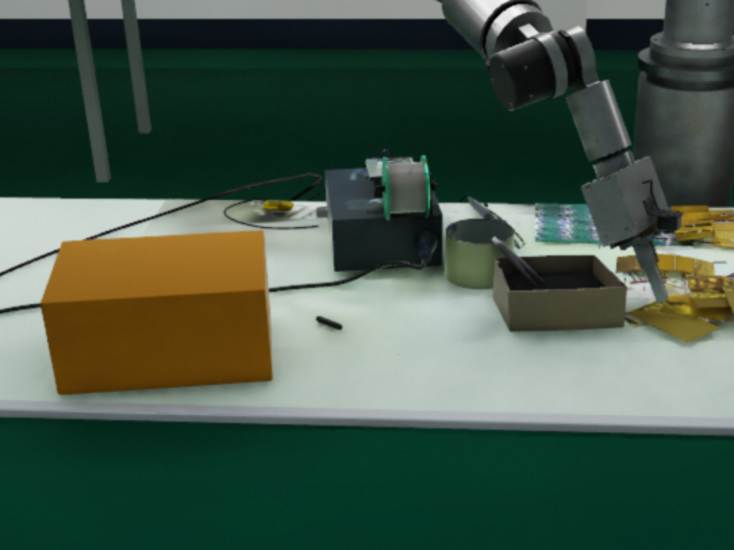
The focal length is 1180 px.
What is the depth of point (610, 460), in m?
1.16
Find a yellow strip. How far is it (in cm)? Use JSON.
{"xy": [711, 296], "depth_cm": 141.3}
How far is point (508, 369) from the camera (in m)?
1.30
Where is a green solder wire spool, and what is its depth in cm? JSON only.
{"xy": [399, 199], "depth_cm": 145.8}
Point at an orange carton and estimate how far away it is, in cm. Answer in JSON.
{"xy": [129, 341], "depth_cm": 124.4}
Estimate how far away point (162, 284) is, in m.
1.25
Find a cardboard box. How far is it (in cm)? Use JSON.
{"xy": [575, 306], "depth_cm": 136.5}
